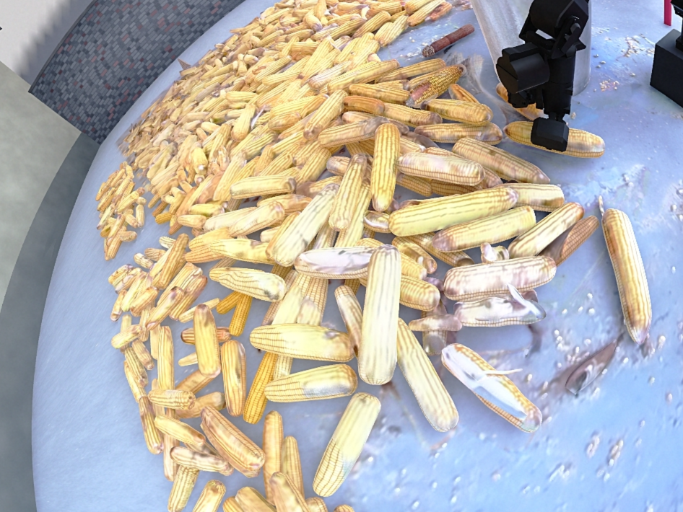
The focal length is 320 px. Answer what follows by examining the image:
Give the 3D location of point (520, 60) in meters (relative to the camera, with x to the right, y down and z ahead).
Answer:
(0.245, -0.264, 0.329)

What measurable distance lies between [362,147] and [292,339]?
18.67 inches

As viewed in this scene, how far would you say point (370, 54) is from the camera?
0.913m

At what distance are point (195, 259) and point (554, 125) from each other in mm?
920

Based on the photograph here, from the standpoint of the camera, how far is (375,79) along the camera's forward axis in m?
0.828

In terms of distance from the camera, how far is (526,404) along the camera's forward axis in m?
0.350

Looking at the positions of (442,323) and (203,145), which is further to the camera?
(203,145)

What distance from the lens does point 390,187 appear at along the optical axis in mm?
587

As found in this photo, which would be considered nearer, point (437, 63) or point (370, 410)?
point (370, 410)

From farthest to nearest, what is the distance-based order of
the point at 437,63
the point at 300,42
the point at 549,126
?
the point at 300,42
the point at 437,63
the point at 549,126

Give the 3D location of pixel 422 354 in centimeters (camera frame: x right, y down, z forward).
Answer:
(12.2, 14.8, 45.5)

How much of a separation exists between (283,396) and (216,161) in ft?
2.925

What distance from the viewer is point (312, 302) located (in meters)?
0.592

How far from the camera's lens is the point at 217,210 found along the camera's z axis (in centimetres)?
91.5

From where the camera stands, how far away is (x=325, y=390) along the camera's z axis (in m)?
0.486

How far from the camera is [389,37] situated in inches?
36.85

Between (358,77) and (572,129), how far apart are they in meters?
0.593
